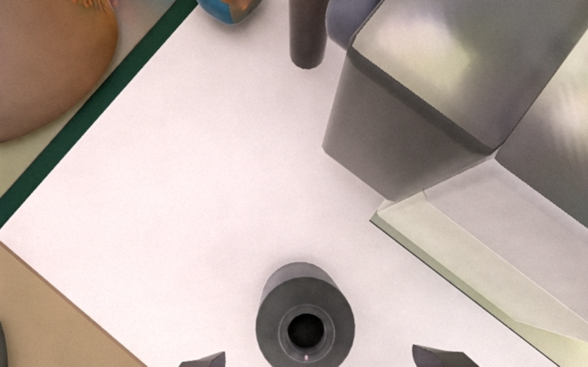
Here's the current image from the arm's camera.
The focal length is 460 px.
How far away from the viewer does the grey hollow cylinder at [302, 297] sit?
A. 37.2 centimetres
B. 23.8 centimetres
C. 58.3 centimetres
B.
Report the depth value at the spot at [35, 121].
A. 16.2 centimetres
B. 38.1 centimetres
C. 10.6 centimetres
D. 24.9 centimetres
B.
Which one is farther, camera-wise: the spot at [560, 262] or the spot at [522, 13]?
A. the spot at [522, 13]
B. the spot at [560, 262]
B.
Please report the distance between the lens and the spot at [460, 262].
A. 32.0 centimetres
B. 15.1 centimetres
A.
The spot at [397, 16] — depth?
A. 35.6 centimetres
B. 7.4 centimetres
C. 3.4 centimetres
D. 16.3 centimetres
D.
